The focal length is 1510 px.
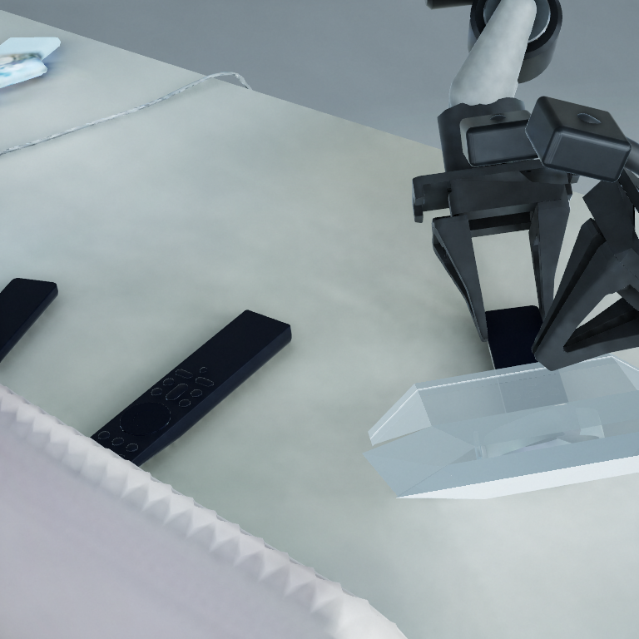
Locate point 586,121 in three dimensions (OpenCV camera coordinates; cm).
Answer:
(13.2, -9.8, 74.4)

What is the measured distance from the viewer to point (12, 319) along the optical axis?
3.324 feet

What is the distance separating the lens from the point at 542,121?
2.451 feet

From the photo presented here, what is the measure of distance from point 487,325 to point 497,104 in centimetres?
13.8

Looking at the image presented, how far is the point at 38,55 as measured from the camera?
1.36 meters

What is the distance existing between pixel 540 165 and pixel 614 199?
4.91 inches

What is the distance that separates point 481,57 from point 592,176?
0.21 m

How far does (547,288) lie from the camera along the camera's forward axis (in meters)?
0.92

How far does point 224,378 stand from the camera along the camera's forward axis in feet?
3.04

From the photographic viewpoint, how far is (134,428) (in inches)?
35.29

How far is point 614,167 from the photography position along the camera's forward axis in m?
0.74

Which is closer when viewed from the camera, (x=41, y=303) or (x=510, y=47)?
(x=510, y=47)

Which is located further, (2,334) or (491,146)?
(2,334)

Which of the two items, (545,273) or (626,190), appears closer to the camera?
(626,190)

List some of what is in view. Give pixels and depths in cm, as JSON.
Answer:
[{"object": "black remote control", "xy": [176, 410], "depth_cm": 90.7}, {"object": "clear plastic container", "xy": [604, 438], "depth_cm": 59.3}, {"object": "cable", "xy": [107, 118], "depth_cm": 126.3}]

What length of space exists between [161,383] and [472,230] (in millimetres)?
220

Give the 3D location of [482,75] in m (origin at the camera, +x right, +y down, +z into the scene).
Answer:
(0.101, -0.151, 0.932)

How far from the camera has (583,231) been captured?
804mm
